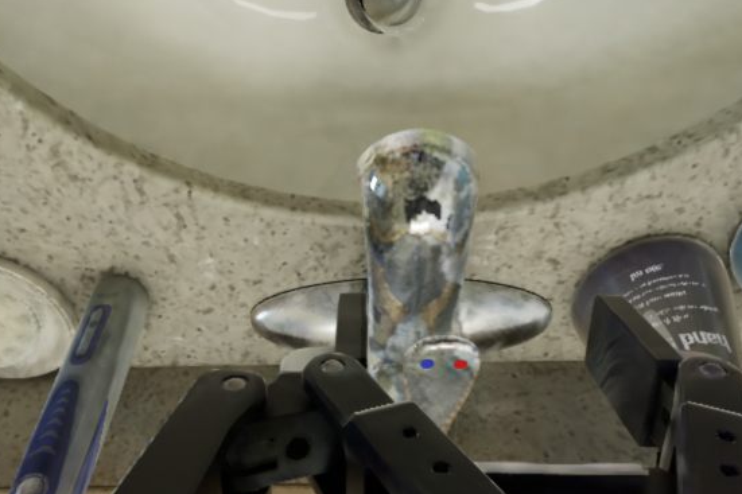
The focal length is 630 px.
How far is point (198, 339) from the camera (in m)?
0.360
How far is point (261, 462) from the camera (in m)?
0.122
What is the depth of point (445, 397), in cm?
20.1
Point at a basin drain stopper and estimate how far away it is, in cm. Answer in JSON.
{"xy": [384, 4], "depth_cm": 37.2}
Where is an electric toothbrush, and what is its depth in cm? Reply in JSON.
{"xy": [119, 322], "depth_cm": 30.4}
